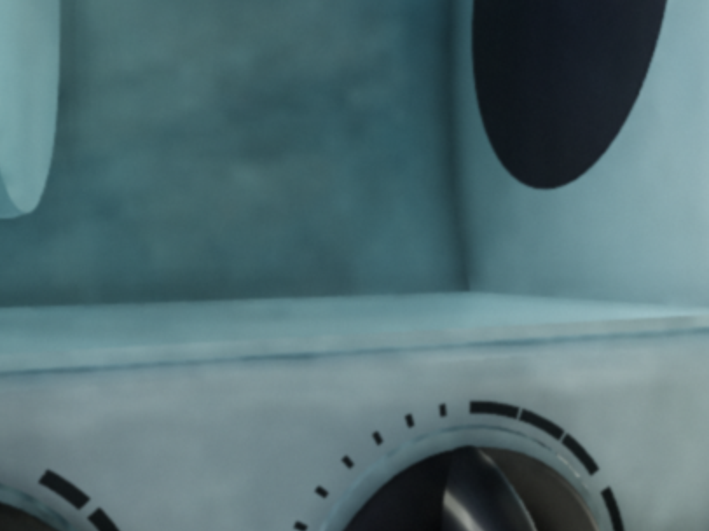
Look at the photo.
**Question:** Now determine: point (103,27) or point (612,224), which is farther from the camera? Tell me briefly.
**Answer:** Looks like point (103,27).

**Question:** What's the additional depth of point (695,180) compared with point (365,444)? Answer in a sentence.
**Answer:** Point (695,180) is 1.2 inches farther back.

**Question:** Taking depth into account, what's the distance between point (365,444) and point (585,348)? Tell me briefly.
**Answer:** Somewhere around 1.2 inches.

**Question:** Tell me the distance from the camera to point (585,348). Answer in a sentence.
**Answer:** It's roughly 3.7 inches from the lens.

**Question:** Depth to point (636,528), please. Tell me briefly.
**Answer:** Somewhere near 3.7 inches.

